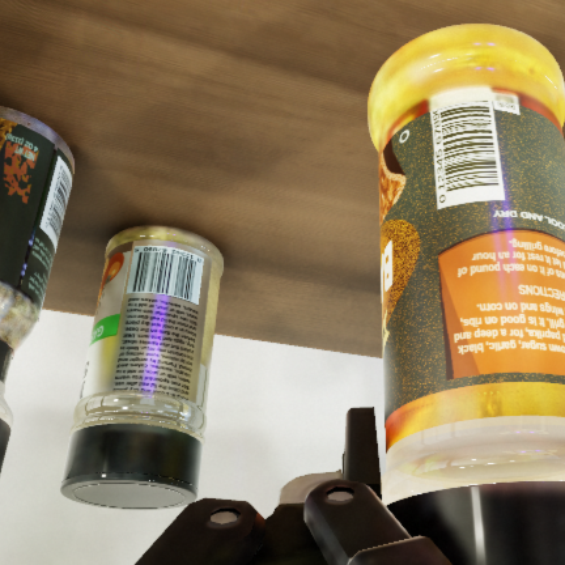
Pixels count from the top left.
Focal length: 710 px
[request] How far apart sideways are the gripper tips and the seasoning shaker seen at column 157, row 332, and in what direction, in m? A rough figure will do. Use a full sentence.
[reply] Relative to the jaws, the side-to-side position of the seasoning shaker seen at column 157, row 332 is 0.12 m to the left.
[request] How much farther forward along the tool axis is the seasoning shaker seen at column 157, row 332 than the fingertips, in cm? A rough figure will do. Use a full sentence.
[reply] Depth-wise, along the approach, the seasoning shaker seen at column 157, row 332 lies in front of the fingers by 14 cm.
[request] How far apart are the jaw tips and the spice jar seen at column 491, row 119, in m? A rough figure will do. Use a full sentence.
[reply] The spice jar seen at column 491, row 119 lies roughly 0.08 m from the fingertips.
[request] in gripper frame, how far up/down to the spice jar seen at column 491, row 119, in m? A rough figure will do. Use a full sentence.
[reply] In the gripper's own frame, the vertical correction needed to align with the spice jar seen at column 491, row 119 is 0.07 m up.
